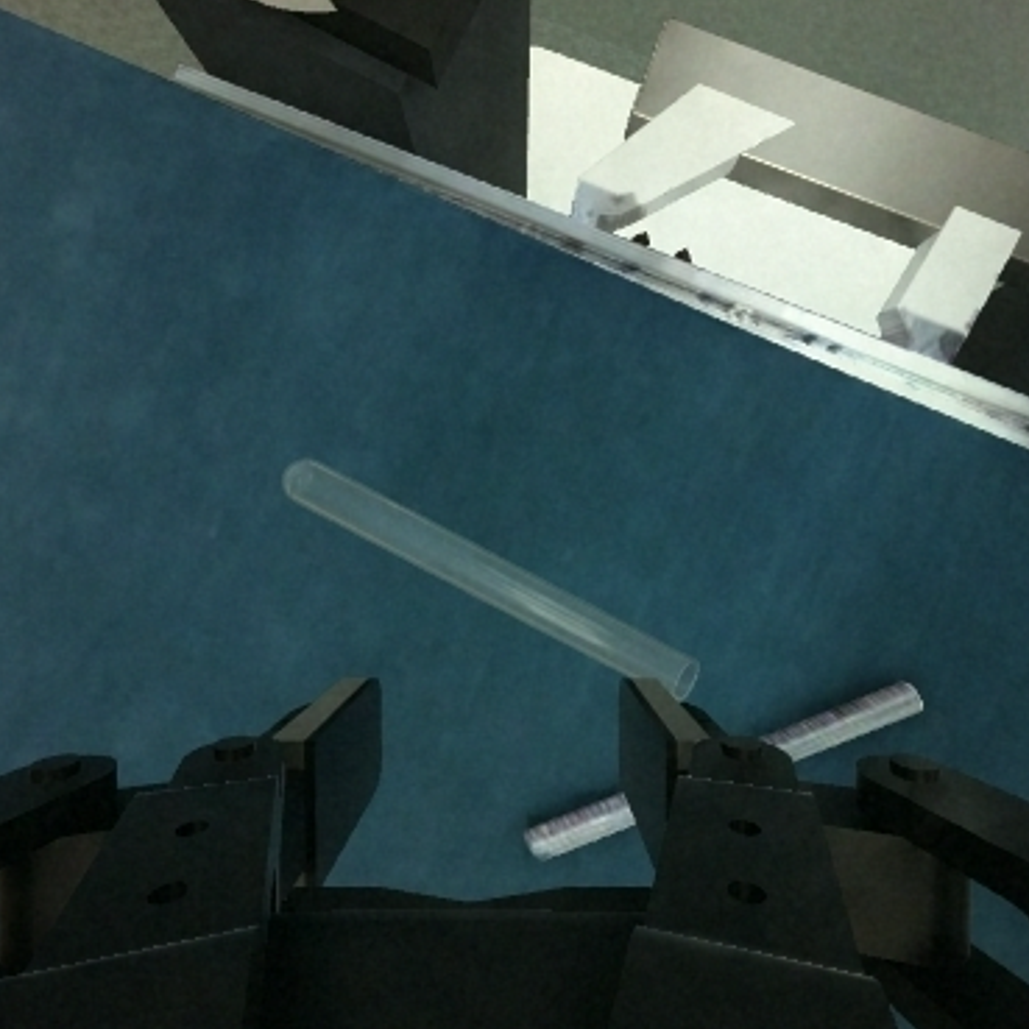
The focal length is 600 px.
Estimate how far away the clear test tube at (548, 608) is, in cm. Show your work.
Physical size ≈ 19.7 cm
Opposite edges: (284, 470), (694, 684)
Apparent size = √((694 - 284)² + (684 - 470)²) = 462 px
Depth = focal length · physical size / apparent size = 600 · 19.7 / 462 = 25.6 cm
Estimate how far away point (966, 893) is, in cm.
6.6
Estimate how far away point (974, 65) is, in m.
1.008
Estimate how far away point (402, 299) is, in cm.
27.7
